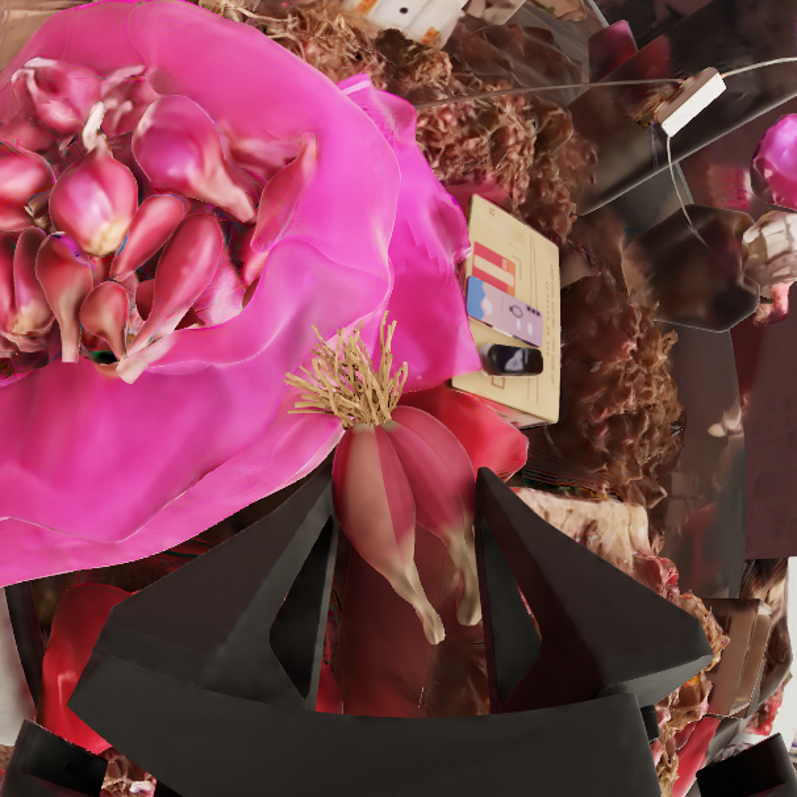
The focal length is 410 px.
In the tool frame, the up-or-down offset from the tool line to the shallot @ (172,126) is 4 inches up.
For the spot at pixel (211,95) versus the spot at pixel (262,378), the item nearer the tool tip is the spot at pixel (262,378).
The distance from the fingertips to the spot at pixel (176,187) is 5 inches.
Seen from the wrist camera, the shallot @ (172,126) is offset from the fingertips by 4 inches to the left.
